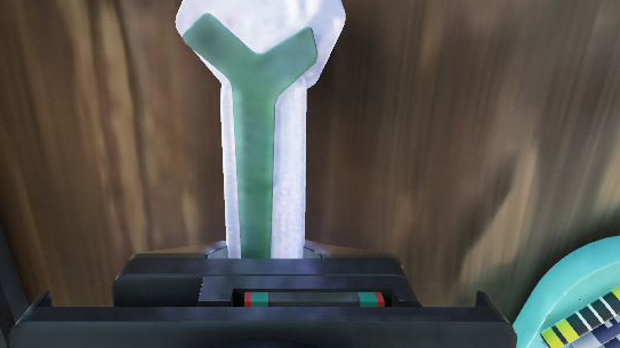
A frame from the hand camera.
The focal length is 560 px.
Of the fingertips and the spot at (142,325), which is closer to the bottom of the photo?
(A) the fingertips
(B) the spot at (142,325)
(B)
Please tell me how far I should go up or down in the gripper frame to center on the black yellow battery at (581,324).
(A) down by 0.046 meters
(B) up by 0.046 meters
(A)
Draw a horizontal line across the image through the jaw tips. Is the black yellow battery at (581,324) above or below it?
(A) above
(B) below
(B)
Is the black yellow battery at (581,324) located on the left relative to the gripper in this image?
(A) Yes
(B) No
(B)
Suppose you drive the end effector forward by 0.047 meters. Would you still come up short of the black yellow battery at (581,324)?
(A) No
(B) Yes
(A)
